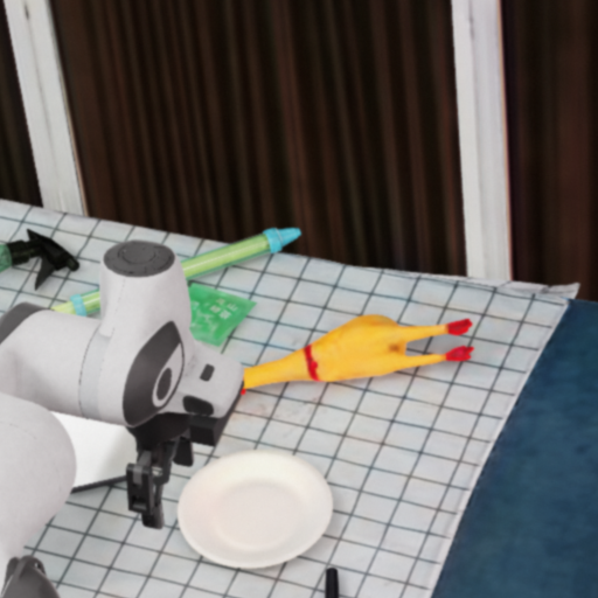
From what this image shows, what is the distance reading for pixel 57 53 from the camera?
4274mm

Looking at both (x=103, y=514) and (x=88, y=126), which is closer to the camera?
(x=103, y=514)

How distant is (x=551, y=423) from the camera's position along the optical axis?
11.952ft

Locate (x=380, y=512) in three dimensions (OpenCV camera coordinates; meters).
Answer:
(0.093, 0.244, 3.568)

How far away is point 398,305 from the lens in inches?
149.41

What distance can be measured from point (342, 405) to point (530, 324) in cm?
25.5

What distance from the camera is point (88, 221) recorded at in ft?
12.934

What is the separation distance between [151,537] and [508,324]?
20.55 inches

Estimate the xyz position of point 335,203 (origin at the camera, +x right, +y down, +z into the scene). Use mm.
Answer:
(50, -129, 4245)

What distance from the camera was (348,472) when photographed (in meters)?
3.614

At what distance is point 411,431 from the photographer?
3650mm

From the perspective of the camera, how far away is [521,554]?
3.510 meters

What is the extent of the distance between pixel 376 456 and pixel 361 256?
0.711 metres

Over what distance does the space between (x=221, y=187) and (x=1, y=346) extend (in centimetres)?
138.9

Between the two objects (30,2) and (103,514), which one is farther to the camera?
(30,2)

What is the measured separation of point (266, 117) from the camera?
4184 millimetres
